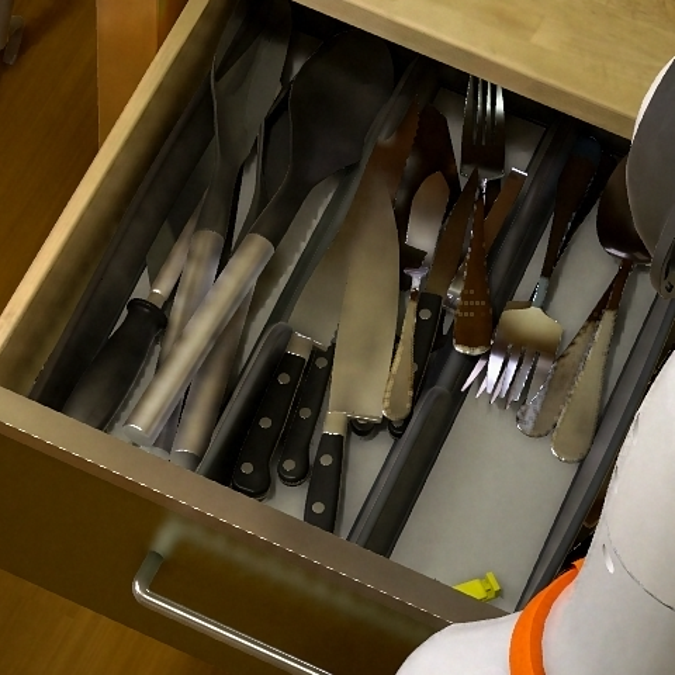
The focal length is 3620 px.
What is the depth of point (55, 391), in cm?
221.0
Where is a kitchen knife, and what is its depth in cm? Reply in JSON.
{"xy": [300, 445], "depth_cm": 221.4}
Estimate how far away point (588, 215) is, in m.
2.323
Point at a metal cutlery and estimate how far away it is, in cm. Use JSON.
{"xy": [473, 335], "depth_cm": 224.8}
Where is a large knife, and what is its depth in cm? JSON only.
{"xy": [364, 336], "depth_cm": 225.2}
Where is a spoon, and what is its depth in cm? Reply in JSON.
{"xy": [554, 391], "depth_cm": 224.8}
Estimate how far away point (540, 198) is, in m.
2.311
